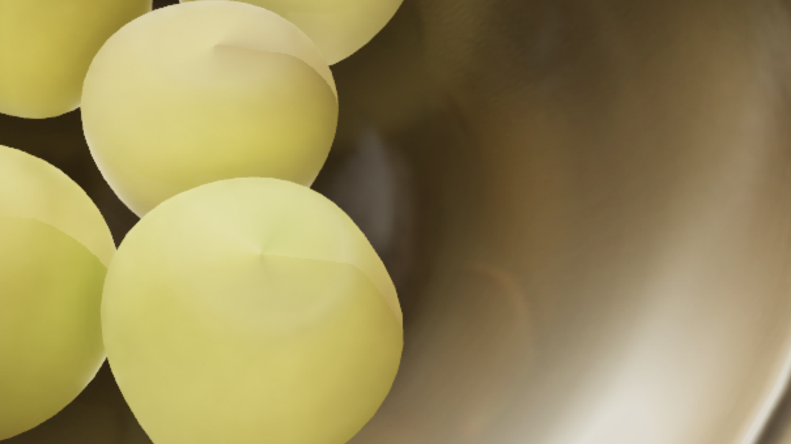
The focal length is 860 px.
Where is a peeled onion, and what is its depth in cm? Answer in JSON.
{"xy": [243, 344], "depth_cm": 13.6}
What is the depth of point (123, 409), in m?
0.18
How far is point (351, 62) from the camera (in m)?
0.25
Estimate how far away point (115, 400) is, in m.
0.18
